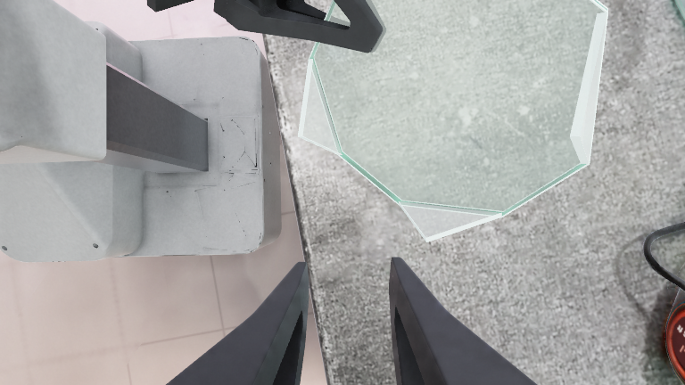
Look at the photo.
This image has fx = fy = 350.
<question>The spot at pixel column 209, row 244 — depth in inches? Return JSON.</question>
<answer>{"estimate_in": 30.9}</answer>
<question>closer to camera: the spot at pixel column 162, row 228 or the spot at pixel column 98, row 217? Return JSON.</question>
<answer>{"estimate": "spot at pixel column 98, row 217"}</answer>
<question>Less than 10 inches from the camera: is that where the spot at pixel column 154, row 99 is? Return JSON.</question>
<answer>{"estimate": false}</answer>
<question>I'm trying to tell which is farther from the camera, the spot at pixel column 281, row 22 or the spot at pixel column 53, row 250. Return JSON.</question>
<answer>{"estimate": "spot at pixel column 53, row 250"}</answer>
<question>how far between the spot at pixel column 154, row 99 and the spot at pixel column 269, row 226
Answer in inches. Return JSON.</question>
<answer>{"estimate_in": 14.7}</answer>
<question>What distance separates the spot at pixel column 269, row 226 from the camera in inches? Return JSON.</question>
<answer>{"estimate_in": 32.9}</answer>
